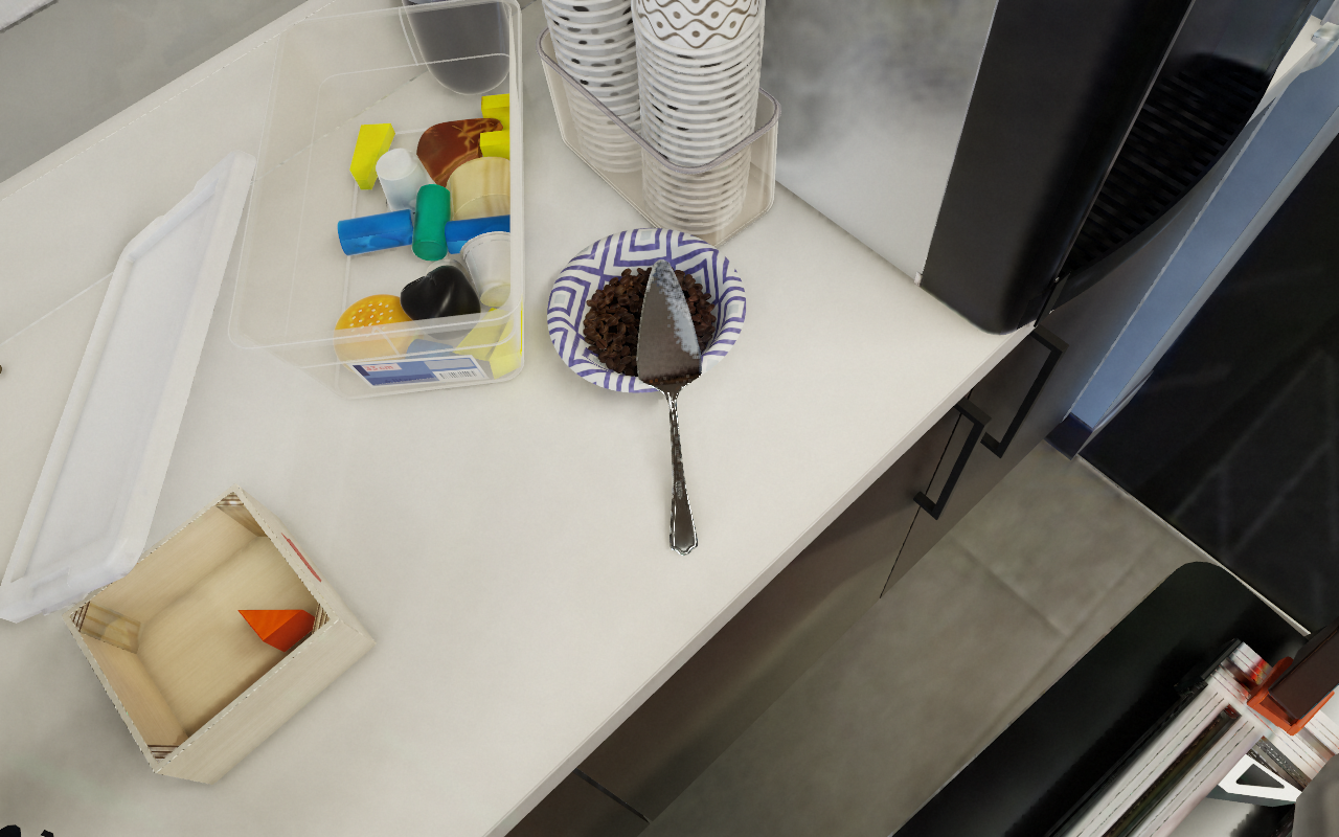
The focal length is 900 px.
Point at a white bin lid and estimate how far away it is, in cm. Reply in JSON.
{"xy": [132, 351], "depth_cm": 67.3}
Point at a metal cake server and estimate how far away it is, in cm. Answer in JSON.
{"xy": [671, 343], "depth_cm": 66.2}
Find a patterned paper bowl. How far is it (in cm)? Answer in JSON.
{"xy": [569, 327], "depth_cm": 68.8}
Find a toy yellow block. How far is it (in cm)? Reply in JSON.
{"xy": [366, 174], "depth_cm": 80.1}
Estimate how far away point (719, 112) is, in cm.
63.5
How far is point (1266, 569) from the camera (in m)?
1.442
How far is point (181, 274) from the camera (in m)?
0.666
